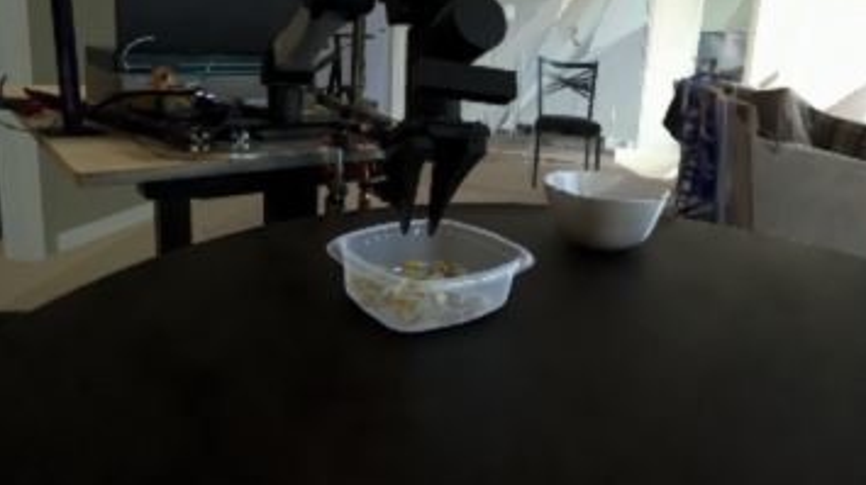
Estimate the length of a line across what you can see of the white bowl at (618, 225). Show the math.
Real size ≈ 13.9 cm
Edges: (549, 209), (662, 209)
Apparent size = 662 - 549 = 113 px
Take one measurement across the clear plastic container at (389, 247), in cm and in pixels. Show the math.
Real size ≈ 17.9 cm
Edges: (346, 288), (528, 252)
Apparent size = √((528 - 346)² + (288 - 252)²) = 186 px
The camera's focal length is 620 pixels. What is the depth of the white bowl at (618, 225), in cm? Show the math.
Distance = focal length × real size / apparent size = 620 × 13.9 / 113 = 76.3 cm
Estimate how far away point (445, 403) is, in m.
0.446
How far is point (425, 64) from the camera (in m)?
0.520
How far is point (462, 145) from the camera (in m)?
0.585
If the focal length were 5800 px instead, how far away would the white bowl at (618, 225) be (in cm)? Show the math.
Distance = focal length × real size / apparent size = 5800 × 13.9 / 113 = 713.5 cm
